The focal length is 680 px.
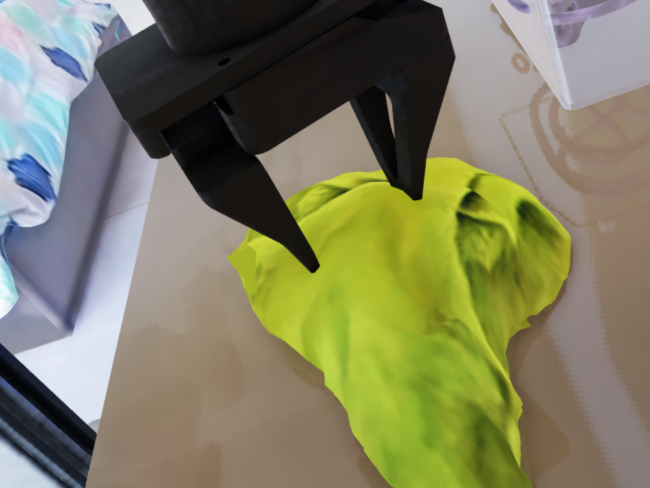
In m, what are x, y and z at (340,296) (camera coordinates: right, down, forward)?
(0.005, 0.018, 0.239)

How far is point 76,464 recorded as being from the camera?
90.4cm

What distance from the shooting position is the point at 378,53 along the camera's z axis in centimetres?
19.8

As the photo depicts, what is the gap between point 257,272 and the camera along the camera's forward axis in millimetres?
278

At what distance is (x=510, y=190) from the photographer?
27.5 cm

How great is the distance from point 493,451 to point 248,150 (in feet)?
0.366

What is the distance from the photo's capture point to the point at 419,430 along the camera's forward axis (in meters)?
0.194

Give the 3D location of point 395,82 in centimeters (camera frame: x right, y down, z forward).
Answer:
(2.2, -5.0, 21.1)

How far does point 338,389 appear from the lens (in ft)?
0.788

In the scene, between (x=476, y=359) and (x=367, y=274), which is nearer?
(x=476, y=359)

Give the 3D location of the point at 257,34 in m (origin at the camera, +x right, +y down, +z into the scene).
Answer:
(-0.018, -0.057, 0.185)

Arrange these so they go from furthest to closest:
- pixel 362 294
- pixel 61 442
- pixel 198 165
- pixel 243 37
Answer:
pixel 61 442 > pixel 362 294 > pixel 198 165 > pixel 243 37

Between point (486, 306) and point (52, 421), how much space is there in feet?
2.604

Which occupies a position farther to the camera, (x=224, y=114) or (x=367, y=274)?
(x=367, y=274)

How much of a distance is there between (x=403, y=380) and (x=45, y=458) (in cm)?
76.6

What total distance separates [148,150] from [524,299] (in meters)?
0.148

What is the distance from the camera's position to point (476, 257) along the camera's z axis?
0.790 feet

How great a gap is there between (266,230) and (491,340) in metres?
0.089

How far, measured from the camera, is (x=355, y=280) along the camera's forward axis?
0.240 m

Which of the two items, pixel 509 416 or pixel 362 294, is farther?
pixel 362 294

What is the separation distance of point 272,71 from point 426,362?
0.098 metres

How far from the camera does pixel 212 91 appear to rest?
0.182 meters

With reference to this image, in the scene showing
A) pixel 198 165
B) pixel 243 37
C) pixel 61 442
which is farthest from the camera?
pixel 61 442
